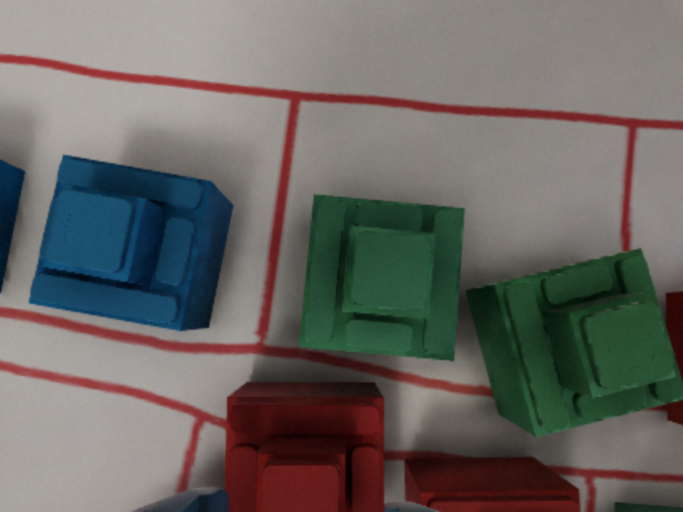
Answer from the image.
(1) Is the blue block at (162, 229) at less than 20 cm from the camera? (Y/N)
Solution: Y
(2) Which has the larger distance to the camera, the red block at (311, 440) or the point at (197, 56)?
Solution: The more distant is the point at (197, 56).
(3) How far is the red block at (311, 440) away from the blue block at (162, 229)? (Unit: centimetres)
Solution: Estimated: 5.3 cm.
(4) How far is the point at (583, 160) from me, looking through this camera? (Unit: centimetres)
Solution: Its depth is about 11.1 cm.
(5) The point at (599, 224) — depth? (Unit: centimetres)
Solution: The point at (599, 224) sits about 10.9 cm away.
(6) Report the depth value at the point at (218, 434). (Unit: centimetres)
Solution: Maybe 9.9 cm.
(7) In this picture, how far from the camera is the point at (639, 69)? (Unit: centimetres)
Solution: The camera is 11.5 cm from the point at (639, 69).
